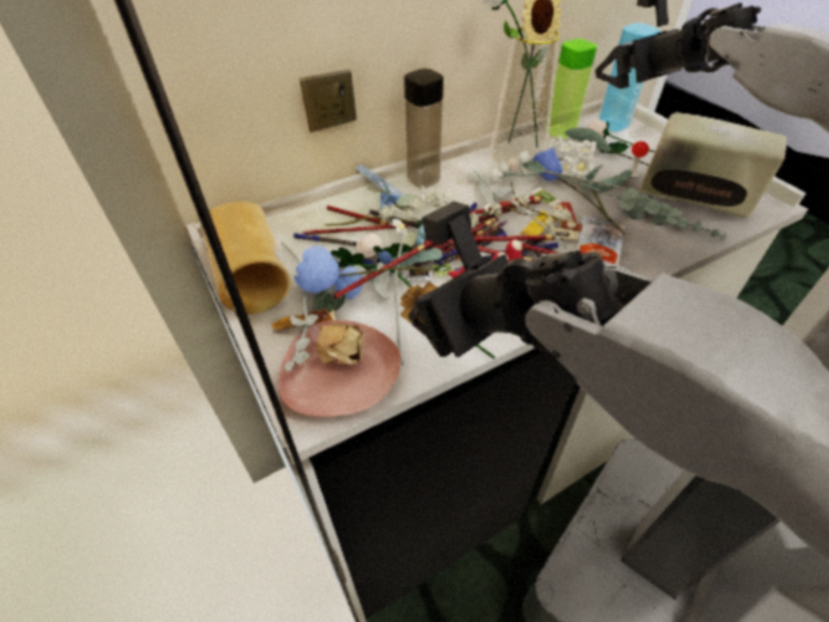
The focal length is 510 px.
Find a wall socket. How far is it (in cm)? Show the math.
Location: (326, 102)
Edges: (325, 73), (335, 126)
Span in pixels = √((335 − 325)² + (126 − 73)²) = 54 px
Real span ≈ 8.7 cm
Depth = focal length × real span / span in pixels = 510 × 8.7 / 54 = 82.2 cm
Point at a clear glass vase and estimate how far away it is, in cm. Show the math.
Location: (513, 127)
Edges: (517, 157), (532, 41)
Span in pixels = √((532 − 517)² + (157 − 41)²) = 117 px
Real span ≈ 20.1 cm
Depth = focal length × real span / span in pixels = 510 × 20.1 / 117 = 87.6 cm
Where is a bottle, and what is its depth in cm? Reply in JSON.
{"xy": [424, 118], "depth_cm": 86.8}
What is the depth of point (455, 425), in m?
0.779
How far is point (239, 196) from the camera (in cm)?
88.3
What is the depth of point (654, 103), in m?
1.318
